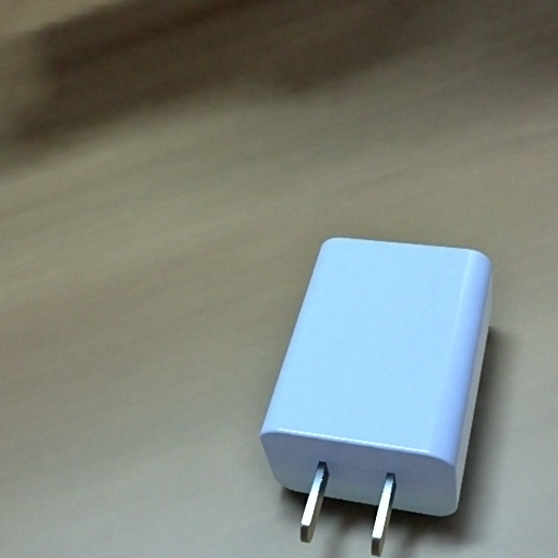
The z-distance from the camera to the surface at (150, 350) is twenty-one centimetres.
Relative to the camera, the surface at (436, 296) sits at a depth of eighteen centimetres.
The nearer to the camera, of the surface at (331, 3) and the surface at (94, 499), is the surface at (94, 499).
